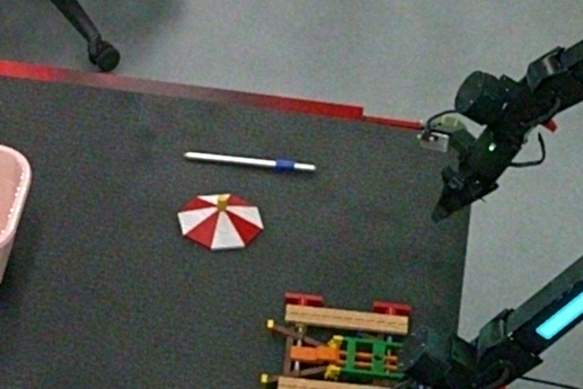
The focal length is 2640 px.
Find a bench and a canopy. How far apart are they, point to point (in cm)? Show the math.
Bench: at (323, 314), depth ≈ 356.7 cm
Canopy: at (205, 219), depth ≈ 369.2 cm
Offset in the image plane ≈ 21.6 cm
Depth offset = 369.2 − 356.7 = 12.5 cm
Straight-line distance = √(offset in the image plane² + depth offset²) = √(21.6² + 12.5²) = 25.0 cm
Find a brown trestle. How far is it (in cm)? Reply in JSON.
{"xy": [280, 330], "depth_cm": 354.3}
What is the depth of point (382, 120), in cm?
398.1
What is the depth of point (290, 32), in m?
5.449
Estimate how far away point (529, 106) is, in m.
3.526
